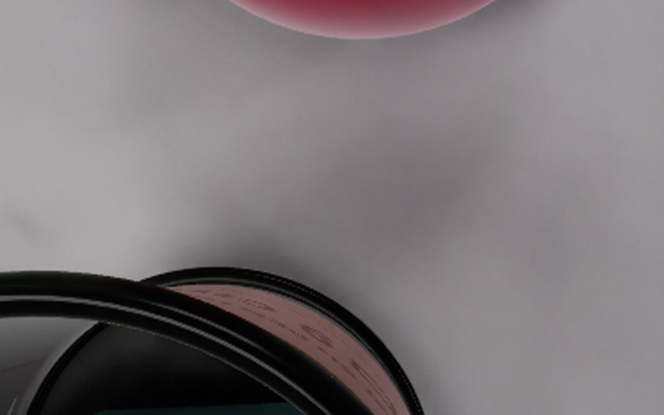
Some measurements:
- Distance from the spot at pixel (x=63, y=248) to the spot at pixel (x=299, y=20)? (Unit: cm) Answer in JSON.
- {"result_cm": 7.3}
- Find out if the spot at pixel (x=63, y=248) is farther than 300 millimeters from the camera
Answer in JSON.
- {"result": false}
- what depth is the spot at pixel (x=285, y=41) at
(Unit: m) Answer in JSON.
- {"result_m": 0.194}
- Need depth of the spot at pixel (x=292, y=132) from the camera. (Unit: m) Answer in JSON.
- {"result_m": 0.193}
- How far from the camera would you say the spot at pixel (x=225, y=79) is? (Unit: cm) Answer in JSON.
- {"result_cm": 19.4}
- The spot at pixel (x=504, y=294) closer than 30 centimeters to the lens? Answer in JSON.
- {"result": true}
